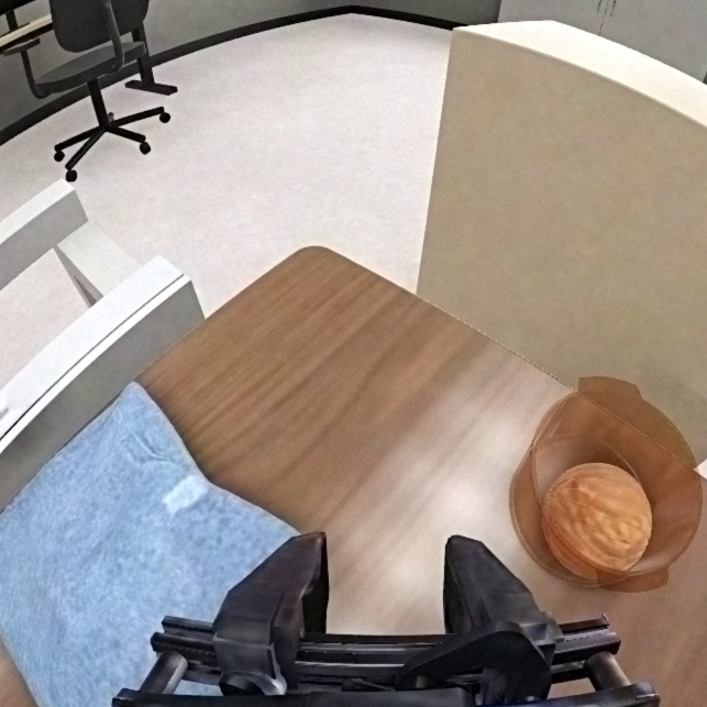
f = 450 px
Of the translucent bowl located at (574,433) and the point at (326,559), the one farther from the camera is the translucent bowl located at (574,433).
The distance between the lens and the point at (294,675) is 3 inches.
The estimated distance from the translucent bowl located at (574,433) to the point at (541,682) is 6 inches.
Relative to the camera, the point at (429,528) sits at a depth of 7 inches.
The distance between the camera and the point at (273,671) comes out to 3 inches.
From the point at (397,376) to the point at (294,675) it is 7 inches.
The distance of the point at (326,559) from the point at (273,671) is about 2 inches.
